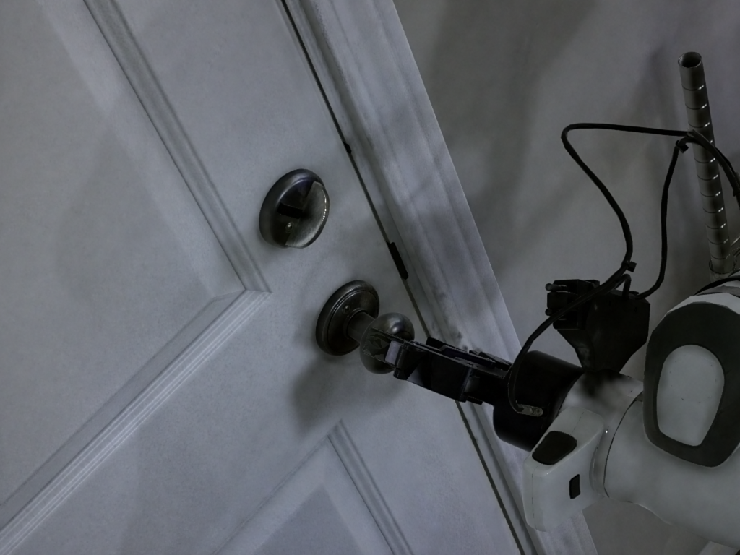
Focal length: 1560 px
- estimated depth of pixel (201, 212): 1122 millimeters
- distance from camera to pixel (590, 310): 1106 millimeters
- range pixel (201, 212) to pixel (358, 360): 251 millimeters
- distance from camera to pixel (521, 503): 1594 millimeters
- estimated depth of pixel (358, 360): 1315 millimeters
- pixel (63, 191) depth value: 1010 millimeters
